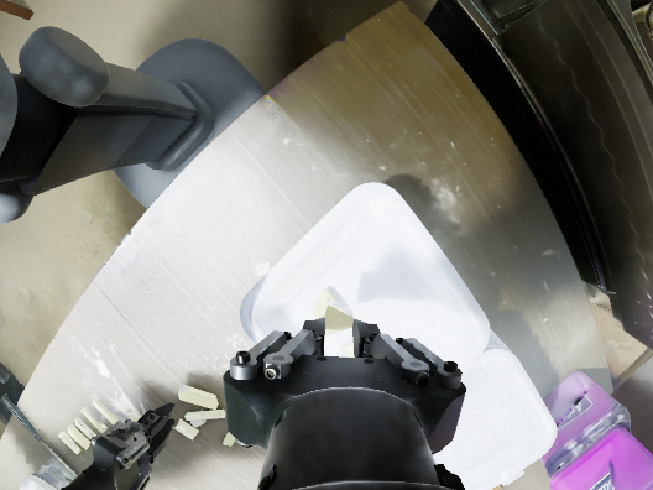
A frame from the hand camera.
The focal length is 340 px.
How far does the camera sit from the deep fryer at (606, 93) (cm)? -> I'd say 20.0cm.
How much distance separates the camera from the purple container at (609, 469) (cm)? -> Close to 20.3cm.
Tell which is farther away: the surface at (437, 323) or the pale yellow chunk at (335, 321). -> It would be the surface at (437, 323).
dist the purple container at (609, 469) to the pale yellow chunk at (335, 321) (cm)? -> 33.0cm or so.
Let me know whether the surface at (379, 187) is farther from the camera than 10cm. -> Yes.
